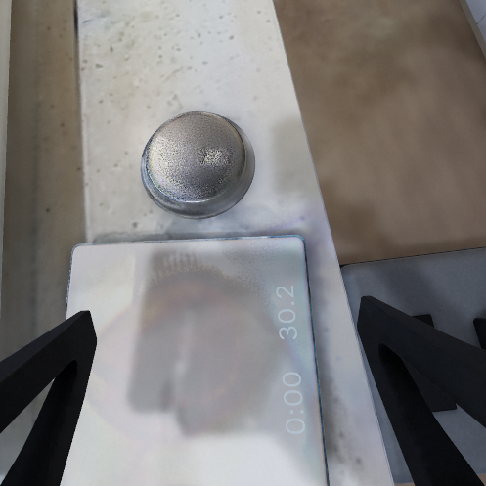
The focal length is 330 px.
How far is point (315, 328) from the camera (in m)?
0.176
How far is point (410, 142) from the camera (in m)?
1.127
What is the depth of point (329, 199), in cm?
108.1
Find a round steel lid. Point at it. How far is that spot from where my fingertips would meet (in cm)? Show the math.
Where the fingertips would meet: pixel (227, 318), depth ≈ 11.1 cm
Round steel lid: pixel (197, 160), depth ≈ 19.0 cm
Forward = object depth - fingertip depth = 19.0 - 11.1 = 7.9 cm
Right of the fingertips ≈ -1.8 cm
Down from the fingertips ≈ -6.2 cm
Total distance = √(forward² + right² + down²) = √(7.9² + (-1.8)² + (-6.2)²) = 10.2 cm
